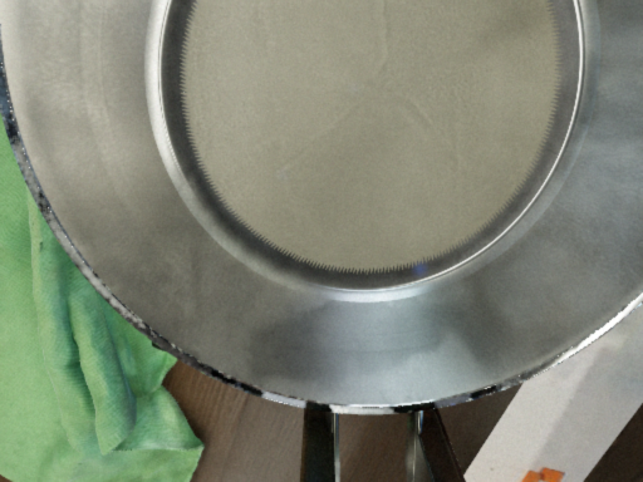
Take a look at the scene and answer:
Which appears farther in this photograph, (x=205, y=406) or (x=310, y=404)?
(x=205, y=406)

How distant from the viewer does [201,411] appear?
270mm

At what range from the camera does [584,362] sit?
1.066 meters

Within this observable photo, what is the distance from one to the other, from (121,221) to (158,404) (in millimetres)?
216

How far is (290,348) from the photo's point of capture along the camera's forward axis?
3.77 inches

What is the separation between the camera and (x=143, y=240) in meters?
0.089

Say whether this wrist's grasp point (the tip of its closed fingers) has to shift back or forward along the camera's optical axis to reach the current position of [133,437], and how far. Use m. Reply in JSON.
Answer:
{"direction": "forward", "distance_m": 0.139}

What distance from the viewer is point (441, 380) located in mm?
92

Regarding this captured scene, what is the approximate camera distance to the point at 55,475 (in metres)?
0.272

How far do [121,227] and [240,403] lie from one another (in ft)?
0.699

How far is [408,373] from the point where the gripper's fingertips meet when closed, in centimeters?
2.7

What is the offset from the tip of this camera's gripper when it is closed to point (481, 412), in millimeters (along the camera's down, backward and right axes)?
(62, -163, 94)

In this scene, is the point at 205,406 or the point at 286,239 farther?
the point at 205,406

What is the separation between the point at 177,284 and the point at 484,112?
8.0cm

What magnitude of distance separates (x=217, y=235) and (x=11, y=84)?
0.049 m

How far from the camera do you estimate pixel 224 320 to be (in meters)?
0.093

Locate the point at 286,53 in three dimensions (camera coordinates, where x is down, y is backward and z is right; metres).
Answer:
(-0.042, -0.090, -0.008)

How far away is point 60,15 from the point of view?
0.074m

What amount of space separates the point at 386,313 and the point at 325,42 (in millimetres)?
65

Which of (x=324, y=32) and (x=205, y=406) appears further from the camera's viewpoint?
(x=205, y=406)

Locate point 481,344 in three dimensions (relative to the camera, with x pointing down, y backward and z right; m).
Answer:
(0.024, -0.094, 0.037)

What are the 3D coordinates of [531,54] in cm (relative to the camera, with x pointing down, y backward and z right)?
(-4.1, -9.0, 4.7)

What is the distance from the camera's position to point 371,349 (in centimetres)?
9.8

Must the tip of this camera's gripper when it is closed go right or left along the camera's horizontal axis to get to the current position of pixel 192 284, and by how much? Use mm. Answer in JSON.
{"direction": "left", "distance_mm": 42}

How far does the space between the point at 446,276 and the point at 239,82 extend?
2.72 inches
